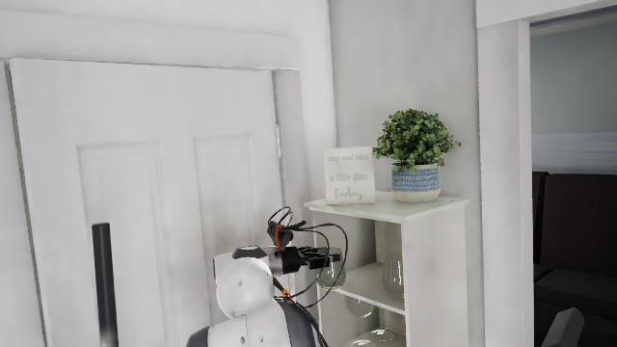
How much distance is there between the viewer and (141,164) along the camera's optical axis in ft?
3.977

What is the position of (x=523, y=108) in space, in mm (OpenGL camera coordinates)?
(592, 179, -1220)

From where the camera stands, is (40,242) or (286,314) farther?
(40,242)

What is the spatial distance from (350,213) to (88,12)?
0.890m

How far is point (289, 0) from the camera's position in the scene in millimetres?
1579

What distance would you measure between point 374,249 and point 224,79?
0.796 metres

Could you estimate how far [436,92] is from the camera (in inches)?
54.93

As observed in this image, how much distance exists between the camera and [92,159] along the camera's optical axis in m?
1.123

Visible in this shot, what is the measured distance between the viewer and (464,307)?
1.356 m

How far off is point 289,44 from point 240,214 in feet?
2.018

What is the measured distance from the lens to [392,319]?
5.257 ft

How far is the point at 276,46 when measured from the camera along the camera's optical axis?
4.987 ft

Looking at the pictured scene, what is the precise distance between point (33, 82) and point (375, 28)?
3.455 ft

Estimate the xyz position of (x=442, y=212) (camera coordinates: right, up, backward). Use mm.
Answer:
(379, -110, -1253)

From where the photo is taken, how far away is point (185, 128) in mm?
1301

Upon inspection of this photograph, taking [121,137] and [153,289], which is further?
[153,289]

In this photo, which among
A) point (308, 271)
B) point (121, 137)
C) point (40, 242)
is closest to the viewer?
point (40, 242)
